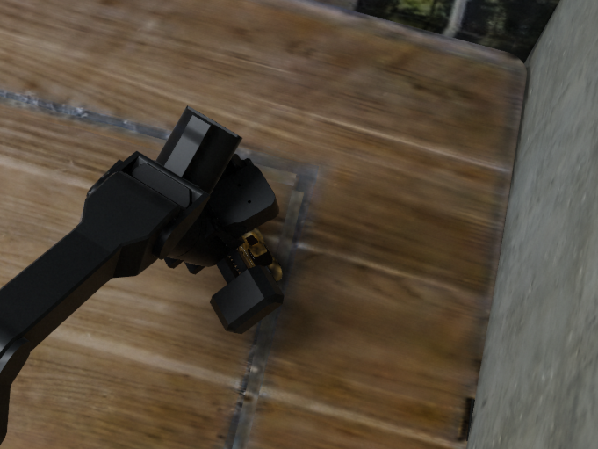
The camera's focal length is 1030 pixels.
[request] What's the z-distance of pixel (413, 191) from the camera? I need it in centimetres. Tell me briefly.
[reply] Maybe 117.8 cm.
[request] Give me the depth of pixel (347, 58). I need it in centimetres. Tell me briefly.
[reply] Close to 126.0 cm.
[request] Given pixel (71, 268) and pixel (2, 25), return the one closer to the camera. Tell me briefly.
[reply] Looks like pixel (71, 268).
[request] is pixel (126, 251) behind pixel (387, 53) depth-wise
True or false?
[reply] False.
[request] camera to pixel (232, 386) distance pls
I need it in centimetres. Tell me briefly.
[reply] Depth: 103.4 cm.
